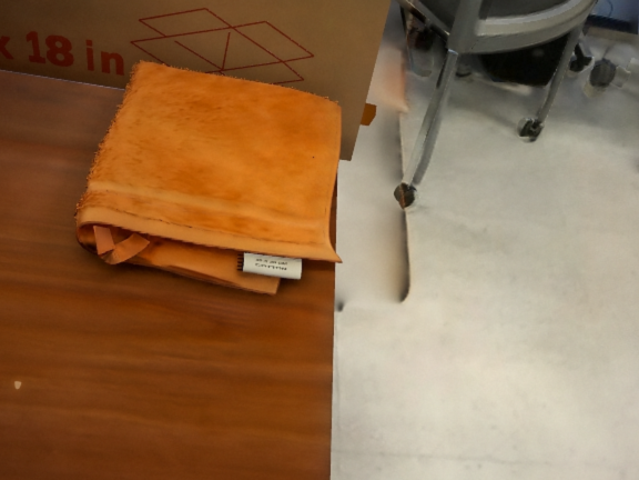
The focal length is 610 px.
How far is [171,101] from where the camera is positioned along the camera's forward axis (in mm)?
468

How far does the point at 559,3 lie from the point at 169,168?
1.149m

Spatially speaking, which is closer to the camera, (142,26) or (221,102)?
(221,102)

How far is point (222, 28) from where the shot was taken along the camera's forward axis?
0.511 meters

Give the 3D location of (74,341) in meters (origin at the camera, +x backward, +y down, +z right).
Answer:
(-0.380, 0.063, -0.152)

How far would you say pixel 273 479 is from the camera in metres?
0.353

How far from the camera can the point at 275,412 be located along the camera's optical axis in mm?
376

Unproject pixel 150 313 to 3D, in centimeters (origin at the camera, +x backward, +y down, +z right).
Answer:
(-40.0, 4.8, -11.0)

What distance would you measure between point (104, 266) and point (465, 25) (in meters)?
0.943

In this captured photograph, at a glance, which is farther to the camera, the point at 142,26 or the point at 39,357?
the point at 142,26

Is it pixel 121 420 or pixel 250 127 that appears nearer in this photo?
pixel 121 420

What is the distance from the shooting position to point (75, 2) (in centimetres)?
49.5

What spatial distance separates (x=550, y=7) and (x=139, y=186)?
3.757 feet

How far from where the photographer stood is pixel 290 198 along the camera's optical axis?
1.447 feet

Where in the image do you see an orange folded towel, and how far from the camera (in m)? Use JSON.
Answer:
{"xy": [166, 173], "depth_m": 0.428}

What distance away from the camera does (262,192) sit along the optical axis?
437 millimetres

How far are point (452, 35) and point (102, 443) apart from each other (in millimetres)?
1036

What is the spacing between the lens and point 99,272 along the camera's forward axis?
41.1 cm
